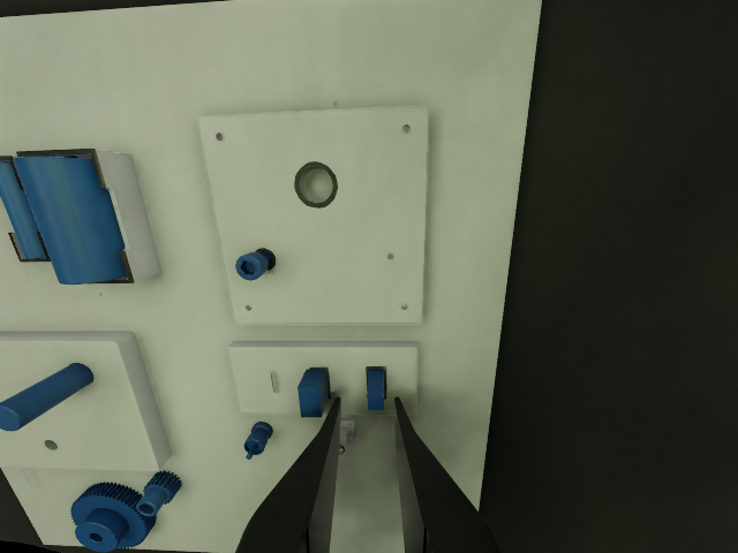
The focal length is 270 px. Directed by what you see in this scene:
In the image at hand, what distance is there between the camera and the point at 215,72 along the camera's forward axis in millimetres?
130

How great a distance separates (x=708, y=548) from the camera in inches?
8.45

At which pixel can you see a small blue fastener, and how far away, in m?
(258, 260), 0.129 m

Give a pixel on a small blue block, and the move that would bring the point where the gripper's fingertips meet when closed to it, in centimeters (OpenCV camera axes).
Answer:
(378,373), offset (0.7, -1.8, 0.3)

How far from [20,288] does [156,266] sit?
0.322ft

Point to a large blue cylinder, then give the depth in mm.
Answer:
[81,243], 127 mm

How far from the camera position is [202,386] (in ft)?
0.607

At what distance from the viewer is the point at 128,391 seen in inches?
6.79

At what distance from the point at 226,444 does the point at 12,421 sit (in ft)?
0.363

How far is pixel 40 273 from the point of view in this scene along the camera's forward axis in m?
0.167

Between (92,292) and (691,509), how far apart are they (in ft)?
1.479

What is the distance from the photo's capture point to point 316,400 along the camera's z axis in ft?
0.501

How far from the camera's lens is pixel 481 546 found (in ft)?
0.270

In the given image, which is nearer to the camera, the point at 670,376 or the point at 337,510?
the point at 670,376

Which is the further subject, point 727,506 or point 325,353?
point 727,506

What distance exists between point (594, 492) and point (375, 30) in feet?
1.093

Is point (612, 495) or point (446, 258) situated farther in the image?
point (612, 495)

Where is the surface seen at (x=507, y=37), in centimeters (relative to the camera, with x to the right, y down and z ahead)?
(6.2, -10.7, 12.1)

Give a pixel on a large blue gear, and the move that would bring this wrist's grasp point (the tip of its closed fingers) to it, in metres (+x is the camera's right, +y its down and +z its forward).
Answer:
(103, 506), offset (-0.208, 0.105, 0.054)

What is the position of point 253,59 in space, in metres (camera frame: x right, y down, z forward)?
(-0.055, -0.104, 0.128)

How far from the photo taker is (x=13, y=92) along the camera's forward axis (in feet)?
0.452
